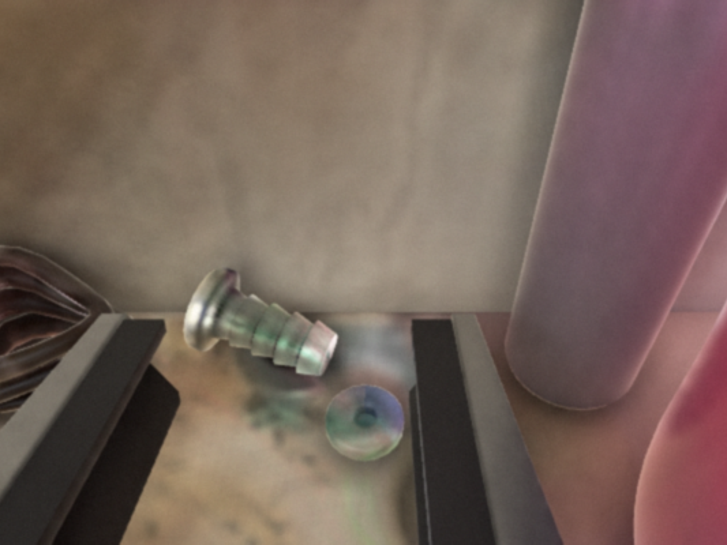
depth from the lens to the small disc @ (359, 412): 14.1cm
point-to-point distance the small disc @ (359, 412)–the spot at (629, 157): 8.1cm
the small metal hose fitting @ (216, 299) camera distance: 14.7cm
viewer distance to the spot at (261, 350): 14.7cm
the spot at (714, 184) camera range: 9.7cm
